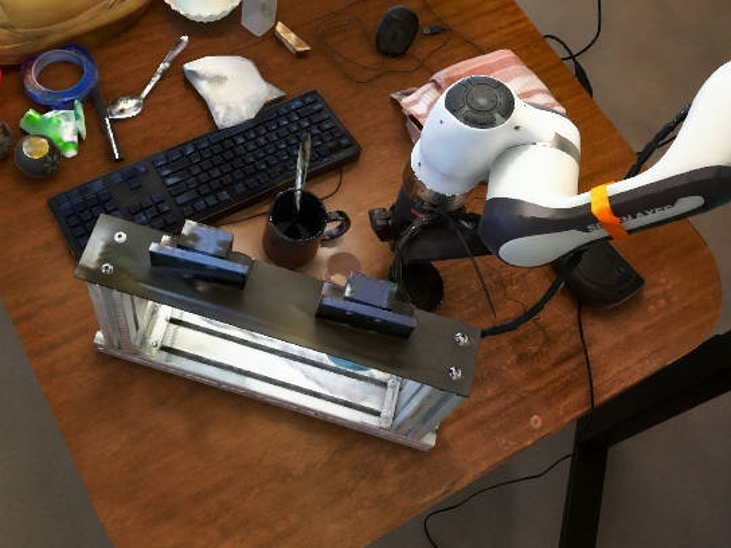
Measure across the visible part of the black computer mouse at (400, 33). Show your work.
Real size ≈ 6.5 cm
Opposite edges: (379, 23), (413, 40)
Size in the image = √((413 - 379)² + (40 - 23)²) = 38 px
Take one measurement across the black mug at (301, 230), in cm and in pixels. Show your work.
Real size ≈ 9.1 cm
Opposite edges: (272, 201), (318, 247)
Size in the image = √((318 - 272)² + (247 - 201)²) = 65 px
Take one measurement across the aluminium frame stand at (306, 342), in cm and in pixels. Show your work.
Real size ≈ 43.7 cm
Opposite edges: (74, 272), (470, 393)
Size in the image = √((470 - 74)² + (393 - 272)²) = 414 px
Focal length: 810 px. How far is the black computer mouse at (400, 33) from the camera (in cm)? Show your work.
Depth = focal length · real size / size in the image = 810 · 6.5 / 38 = 138.6 cm
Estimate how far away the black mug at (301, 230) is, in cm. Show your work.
Depth = focal length · real size / size in the image = 810 · 9.1 / 65 = 113.4 cm
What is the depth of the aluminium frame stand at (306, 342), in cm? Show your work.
Depth = focal length · real size / size in the image = 810 · 43.7 / 414 = 85.5 cm
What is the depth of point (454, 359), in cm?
86.9
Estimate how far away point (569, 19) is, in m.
2.50
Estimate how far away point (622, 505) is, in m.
1.90
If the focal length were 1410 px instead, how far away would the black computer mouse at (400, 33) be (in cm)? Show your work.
Depth = focal length · real size / size in the image = 1410 · 6.5 / 38 = 241.2 cm
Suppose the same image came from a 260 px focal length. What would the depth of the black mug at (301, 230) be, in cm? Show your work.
Depth = focal length · real size / size in the image = 260 · 9.1 / 65 = 36.4 cm
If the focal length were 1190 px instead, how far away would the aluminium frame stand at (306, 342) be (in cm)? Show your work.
Depth = focal length · real size / size in the image = 1190 · 43.7 / 414 = 125.6 cm
